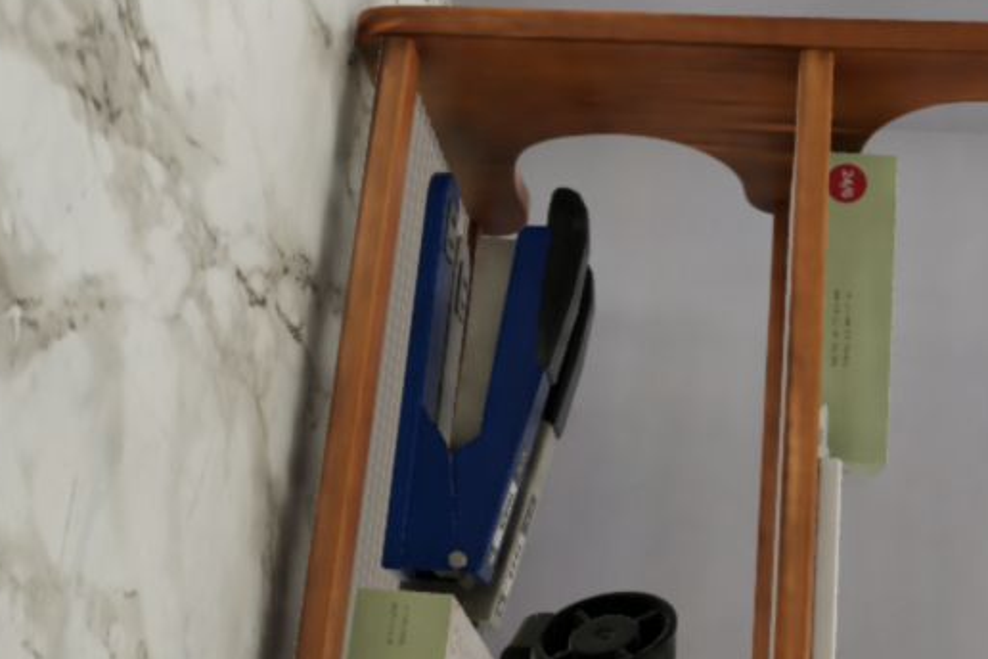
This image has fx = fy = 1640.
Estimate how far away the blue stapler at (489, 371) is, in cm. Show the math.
True size ≈ 12.8 cm
Opposite edges: (462, 586), (506, 239)
Apparent size = √((506 − 462)² + (586 − 239)²) = 350 px
Depth = focal length × true size ÷ apparent size = 1640 × 12.8 ÷ 350 = 60.0 cm
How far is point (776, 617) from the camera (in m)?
0.473
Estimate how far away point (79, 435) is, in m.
0.354
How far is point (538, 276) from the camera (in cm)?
60.3
